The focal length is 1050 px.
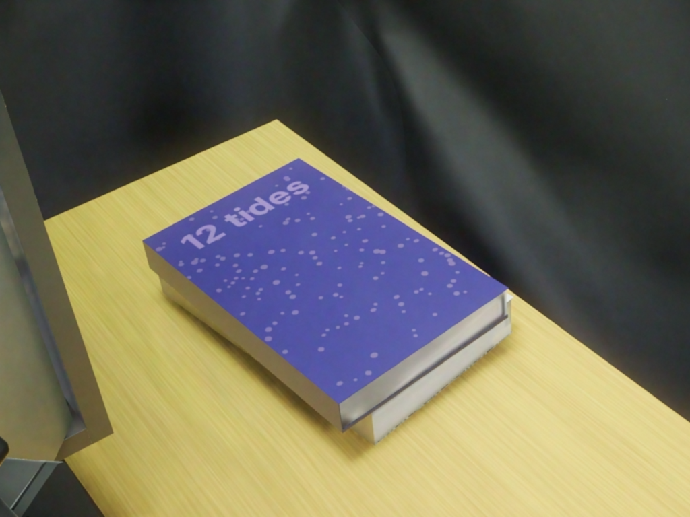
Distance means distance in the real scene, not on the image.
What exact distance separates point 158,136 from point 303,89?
201 mm

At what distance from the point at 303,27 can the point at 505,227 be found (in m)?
0.35

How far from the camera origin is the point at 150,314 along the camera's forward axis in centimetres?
97.3

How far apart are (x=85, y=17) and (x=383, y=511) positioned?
649mm

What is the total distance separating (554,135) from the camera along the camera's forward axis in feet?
4.11

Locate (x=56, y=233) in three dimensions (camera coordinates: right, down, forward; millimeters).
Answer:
(-297, -26, 1084)

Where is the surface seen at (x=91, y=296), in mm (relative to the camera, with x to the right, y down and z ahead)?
(-241, 36, 1000)

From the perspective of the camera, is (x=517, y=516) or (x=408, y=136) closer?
(x=517, y=516)

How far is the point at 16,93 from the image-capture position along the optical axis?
3.509ft

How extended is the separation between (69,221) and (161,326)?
211 millimetres

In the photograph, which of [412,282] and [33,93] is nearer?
[412,282]

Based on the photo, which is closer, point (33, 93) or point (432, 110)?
point (33, 93)

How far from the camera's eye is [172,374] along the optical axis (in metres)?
0.91

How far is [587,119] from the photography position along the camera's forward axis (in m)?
1.23

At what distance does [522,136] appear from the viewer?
1269mm

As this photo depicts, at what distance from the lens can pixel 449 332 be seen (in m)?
0.82

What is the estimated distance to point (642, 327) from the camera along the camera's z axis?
127.4 cm
